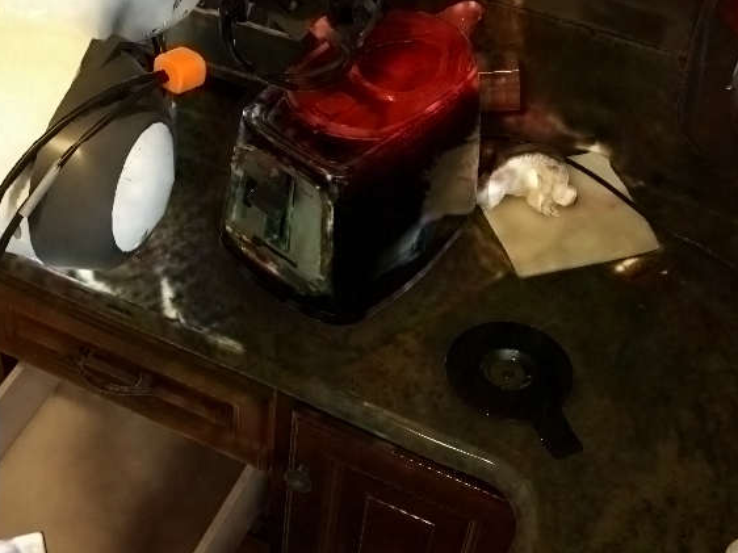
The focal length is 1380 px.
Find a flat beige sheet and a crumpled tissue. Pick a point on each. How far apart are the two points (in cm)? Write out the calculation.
Flat beige sheet: pixel (606, 222), depth ≈ 142.8 cm
Crumpled tissue: pixel (549, 170), depth ≈ 144.5 cm
Gap in the image plane ≈ 7.7 cm
Depth gap = 144.5 − 142.8 = 1.7 cm
Total distance = √(gap in the image plane² + depth gap²) = √(7.7² + 1.7²) = 7.9 cm
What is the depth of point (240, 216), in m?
1.34
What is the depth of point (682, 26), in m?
1.58
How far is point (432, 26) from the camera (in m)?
1.32
